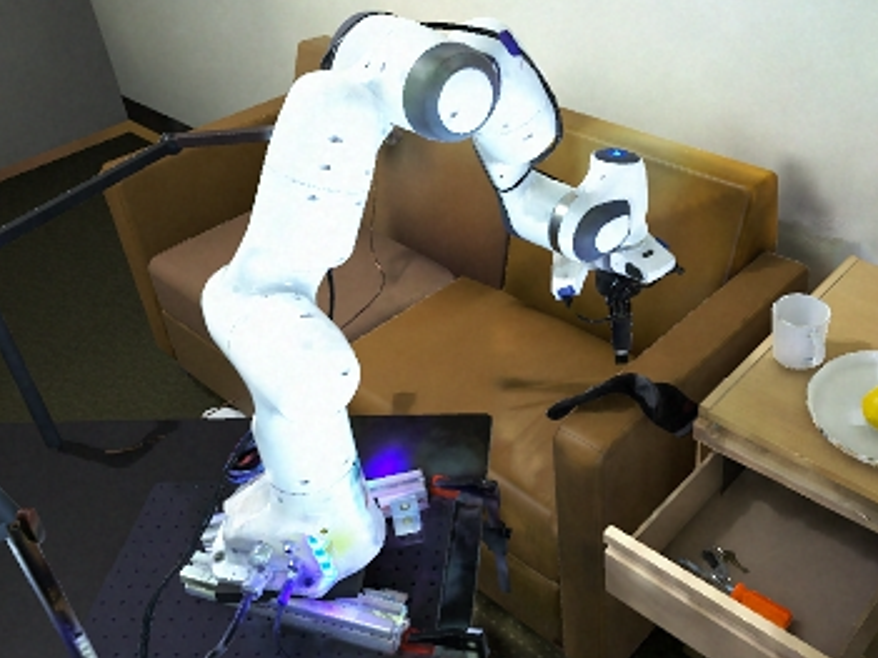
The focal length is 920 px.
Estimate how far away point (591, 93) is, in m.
2.332
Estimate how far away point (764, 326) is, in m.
1.801
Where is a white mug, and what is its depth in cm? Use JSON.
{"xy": [799, 318], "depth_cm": 157.1}
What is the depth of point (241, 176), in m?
2.669
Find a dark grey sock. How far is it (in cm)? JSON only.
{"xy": [671, 406], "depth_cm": 155.9}
